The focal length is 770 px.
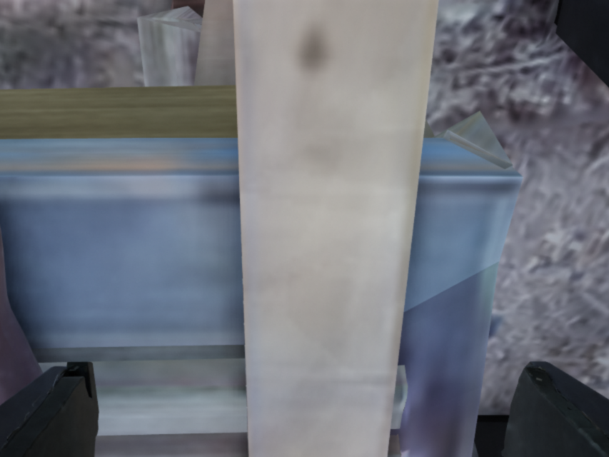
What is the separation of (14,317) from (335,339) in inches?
2.51

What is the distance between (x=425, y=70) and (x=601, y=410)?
5.5 cm

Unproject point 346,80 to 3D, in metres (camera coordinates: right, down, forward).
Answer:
(0.006, -0.022, 0.114)

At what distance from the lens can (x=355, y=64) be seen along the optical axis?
113mm

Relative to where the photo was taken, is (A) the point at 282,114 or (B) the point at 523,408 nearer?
(B) the point at 523,408

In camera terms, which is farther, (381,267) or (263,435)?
(263,435)

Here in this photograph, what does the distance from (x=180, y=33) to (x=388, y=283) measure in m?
0.336

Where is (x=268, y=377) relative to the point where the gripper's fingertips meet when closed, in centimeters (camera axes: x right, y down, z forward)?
(-0.6, 0.6, 4.5)

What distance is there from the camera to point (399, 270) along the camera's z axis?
0.437 ft

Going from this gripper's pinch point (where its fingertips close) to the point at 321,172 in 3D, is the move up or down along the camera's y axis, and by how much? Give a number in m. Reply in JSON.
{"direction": "up", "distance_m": 0.032}

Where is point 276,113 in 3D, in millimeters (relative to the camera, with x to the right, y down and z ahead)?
(-4, -17, 117)

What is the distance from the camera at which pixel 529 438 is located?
9.2 centimetres

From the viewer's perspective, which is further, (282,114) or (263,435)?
(263,435)

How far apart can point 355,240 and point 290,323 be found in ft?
0.069

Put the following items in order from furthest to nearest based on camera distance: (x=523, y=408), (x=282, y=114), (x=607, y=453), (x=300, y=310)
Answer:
(x=300, y=310), (x=282, y=114), (x=523, y=408), (x=607, y=453)

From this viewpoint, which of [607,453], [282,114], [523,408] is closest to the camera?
[607,453]

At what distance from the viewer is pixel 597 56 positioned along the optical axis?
428 mm

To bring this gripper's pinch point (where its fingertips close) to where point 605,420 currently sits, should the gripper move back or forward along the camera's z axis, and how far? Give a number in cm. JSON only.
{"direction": "back", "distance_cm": 2.0}

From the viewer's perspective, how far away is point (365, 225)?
0.128m

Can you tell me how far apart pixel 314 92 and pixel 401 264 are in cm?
3.5

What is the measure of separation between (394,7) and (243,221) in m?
0.042

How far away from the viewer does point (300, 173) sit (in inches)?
4.82

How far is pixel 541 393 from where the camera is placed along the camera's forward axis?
0.088 metres

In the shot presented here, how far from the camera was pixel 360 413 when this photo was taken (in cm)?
15.1

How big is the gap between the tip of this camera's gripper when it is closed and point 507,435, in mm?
27

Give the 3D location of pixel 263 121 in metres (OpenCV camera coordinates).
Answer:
(-0.006, -0.016, 0.118)

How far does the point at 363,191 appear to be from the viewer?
125mm
